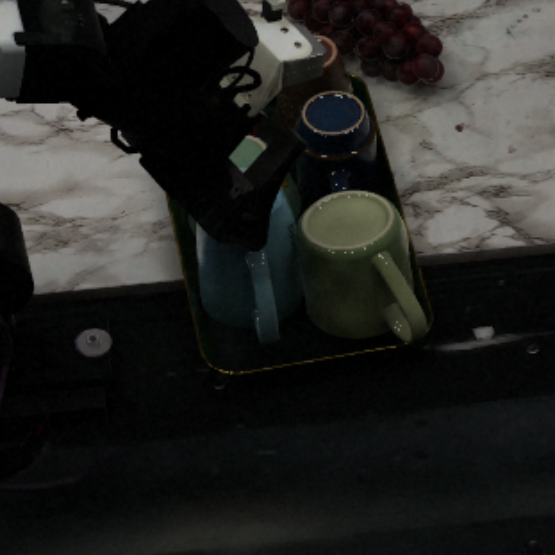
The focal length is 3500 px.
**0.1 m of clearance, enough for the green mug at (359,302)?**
Yes

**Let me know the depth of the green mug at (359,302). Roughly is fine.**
About 2.7 m from the camera.

